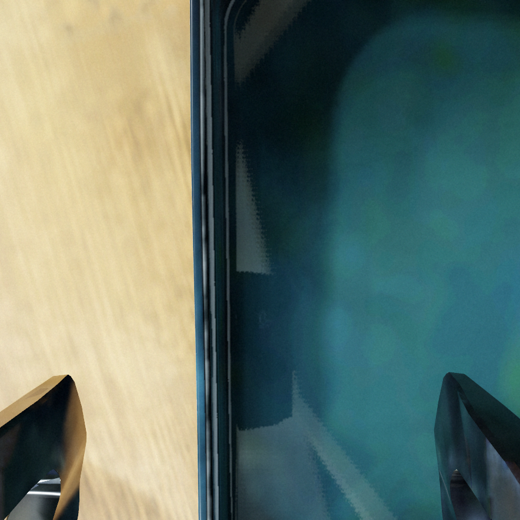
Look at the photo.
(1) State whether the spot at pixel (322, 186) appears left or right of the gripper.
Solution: right
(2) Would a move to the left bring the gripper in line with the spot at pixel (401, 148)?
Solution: nope
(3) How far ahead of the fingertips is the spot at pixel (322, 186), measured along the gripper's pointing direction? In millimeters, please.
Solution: 62 millimeters
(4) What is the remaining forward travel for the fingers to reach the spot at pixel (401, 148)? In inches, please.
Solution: 2.8 inches
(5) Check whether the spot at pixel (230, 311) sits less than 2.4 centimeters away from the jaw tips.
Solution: nope
